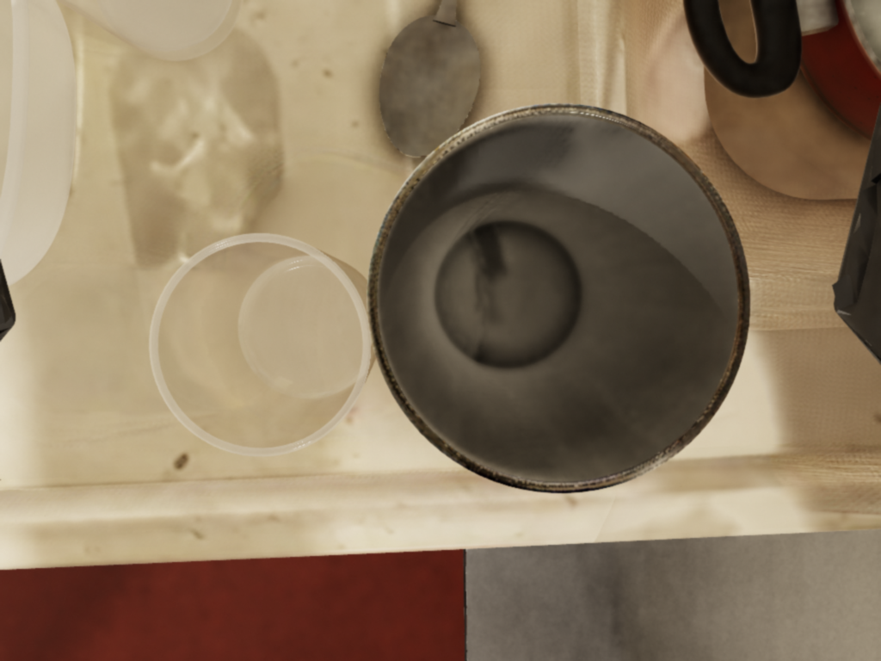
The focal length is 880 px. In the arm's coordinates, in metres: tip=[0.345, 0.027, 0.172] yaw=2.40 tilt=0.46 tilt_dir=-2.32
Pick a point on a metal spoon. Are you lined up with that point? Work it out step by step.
Metal spoon: pixel (420, 89)
Spot straight below the gripper: (431, 260)
Offset right in the picture ≈ -0.003 m
Offset up in the picture ≈ 0.073 m
Picture right, in the arm's axes = (cos(yaw), sin(yaw)) = (cos(2.40), sin(2.40)) = (-0.737, 0.675)
Picture up, in the arm's axes = (-sin(yaw), cos(yaw)) = (-0.675, -0.737)
Move = offset right * picture right + offset up * picture up = -0.003 * (-0.737, 0.675) + 0.073 * (-0.675, -0.737) = (-0.047, -0.056) m
Goal = tip + move = (0.345, 0.027) + (-0.047, -0.056) = (0.298, -0.029) m
Distance to move = sqrt((-0.047)^2 + (-0.056)^2) = 0.073 m
Lined up (within 0.02 m)? 0.073 >= 0.02, so no
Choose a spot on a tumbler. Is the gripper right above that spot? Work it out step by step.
Tumbler: pixel (564, 281)
Spot straight below the gripper: (431, 260)
Offset right in the picture ≈ 0.053 m
Offset up in the picture ≈ -0.008 m
Picture right, in the arm's axes = (cos(yaw), sin(yaw)) = (cos(2.40), sin(2.40)) = (-0.737, 0.675)
Picture up, in the arm's axes = (-sin(yaw), cos(yaw)) = (-0.675, -0.737)
Move = offset right * picture right + offset up * picture up = 0.053 * (-0.737, 0.675) + (-0.008) * (-0.675, -0.737) = (-0.034, 0.042) m
Goal = tip + move = (0.345, 0.027) + (-0.034, 0.042) = (0.311, 0.069) m
Distance to move = sqrt((-0.034)^2 + 0.042^2) = 0.054 m
Lined up (within 0.02 m)? 0.054 >= 0.02, so no
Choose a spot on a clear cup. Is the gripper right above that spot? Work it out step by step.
Clear cup: pixel (253, 324)
Spot straight below the gripper: (431, 260)
Offset right in the picture ≈ -0.075 m
Offset up in the picture ≈ -0.024 m
Picture right, in the arm's axes = (cos(yaw), sin(yaw)) = (cos(2.40), sin(2.40)) = (-0.737, 0.675)
Picture up, in the arm's axes = (-sin(yaw), cos(yaw)) = (-0.675, -0.737)
Move = offset right * picture right + offset up * picture up = -0.075 * (-0.737, 0.675) + (-0.024) * (-0.675, -0.737) = (0.071, -0.033) m
Goal = tip + move = (0.345, 0.027) + (0.071, -0.033) = (0.416, -0.006) m
Distance to move = sqrt(0.071^2 + (-0.033)^2) = 0.078 m
Lined up (within 0.02 m)? 0.078 >= 0.02, so no
